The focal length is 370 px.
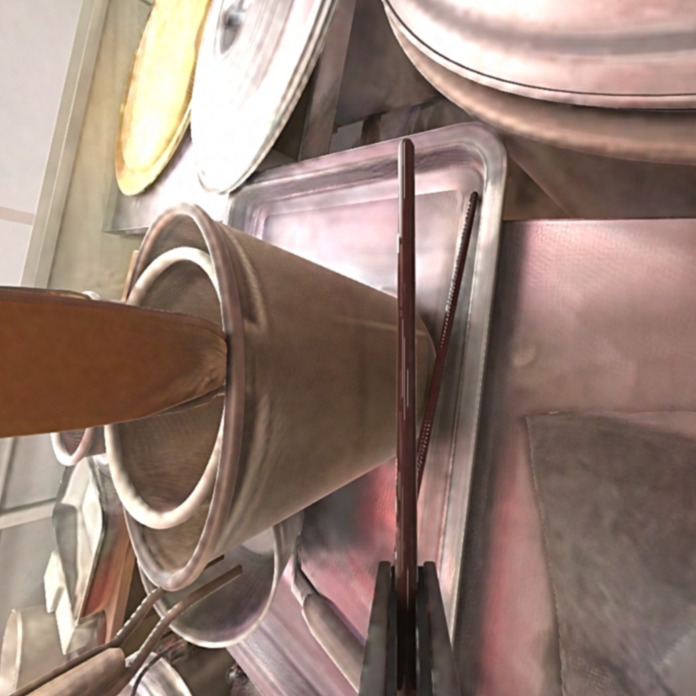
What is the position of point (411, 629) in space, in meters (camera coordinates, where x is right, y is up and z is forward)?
(0.023, -0.084, 0.129)

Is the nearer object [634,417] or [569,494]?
[634,417]

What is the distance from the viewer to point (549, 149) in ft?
0.545

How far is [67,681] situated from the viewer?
0.145 metres

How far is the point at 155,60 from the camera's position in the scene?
0.730m

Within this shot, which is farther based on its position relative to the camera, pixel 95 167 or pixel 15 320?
pixel 95 167

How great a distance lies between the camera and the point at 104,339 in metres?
0.103

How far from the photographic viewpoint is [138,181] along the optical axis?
80.5 centimetres

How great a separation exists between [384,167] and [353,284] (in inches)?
4.89

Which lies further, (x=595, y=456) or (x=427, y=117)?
(x=427, y=117)

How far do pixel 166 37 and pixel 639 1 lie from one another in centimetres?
89.8

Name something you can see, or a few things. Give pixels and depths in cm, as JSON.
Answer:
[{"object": "steel lid", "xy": [272, 59], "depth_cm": 29.4}]

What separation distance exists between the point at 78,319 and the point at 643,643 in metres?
0.249

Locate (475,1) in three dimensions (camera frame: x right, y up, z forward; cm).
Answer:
(6.2, 16.8, 14.4)

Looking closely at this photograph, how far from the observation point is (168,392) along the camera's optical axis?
112 millimetres

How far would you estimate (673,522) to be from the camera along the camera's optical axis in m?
0.157

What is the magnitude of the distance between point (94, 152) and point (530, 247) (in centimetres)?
114.6

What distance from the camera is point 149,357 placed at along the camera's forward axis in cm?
10.9
